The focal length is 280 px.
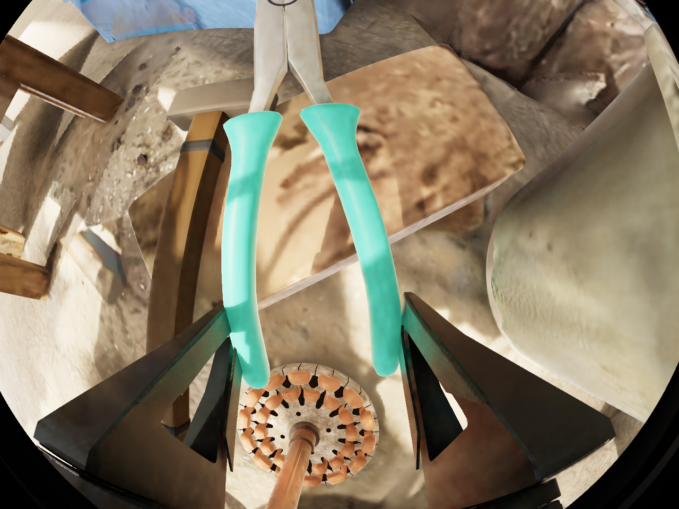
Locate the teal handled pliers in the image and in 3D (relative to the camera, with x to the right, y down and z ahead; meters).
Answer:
[343, 119], at (0.001, -0.041, 0.076)

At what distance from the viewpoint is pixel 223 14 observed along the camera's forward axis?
247mm

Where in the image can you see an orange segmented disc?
[307,416]

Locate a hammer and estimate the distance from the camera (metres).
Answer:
(210, 113), 0.150 metres

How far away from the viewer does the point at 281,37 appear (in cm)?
6.9

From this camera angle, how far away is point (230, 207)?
0.079m

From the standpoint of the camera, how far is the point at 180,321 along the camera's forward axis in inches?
5.41

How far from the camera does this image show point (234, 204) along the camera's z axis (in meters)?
0.079

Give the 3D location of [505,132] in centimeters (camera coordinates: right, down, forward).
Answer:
(12.1, -8.9, 16.2)

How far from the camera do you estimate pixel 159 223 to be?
16.2cm

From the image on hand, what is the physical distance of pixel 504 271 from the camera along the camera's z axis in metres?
0.183

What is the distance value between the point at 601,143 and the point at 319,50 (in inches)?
5.21

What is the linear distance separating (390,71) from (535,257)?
16.3 cm

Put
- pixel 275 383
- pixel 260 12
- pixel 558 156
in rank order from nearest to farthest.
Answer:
pixel 260 12 → pixel 558 156 → pixel 275 383

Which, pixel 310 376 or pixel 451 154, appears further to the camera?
pixel 310 376

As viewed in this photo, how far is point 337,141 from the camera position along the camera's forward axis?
0.078 metres

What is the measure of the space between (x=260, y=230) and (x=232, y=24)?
1.111 feet

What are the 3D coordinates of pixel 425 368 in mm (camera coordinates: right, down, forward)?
(30, 39, 86)

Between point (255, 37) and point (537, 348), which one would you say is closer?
point (255, 37)

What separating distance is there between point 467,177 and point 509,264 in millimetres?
72
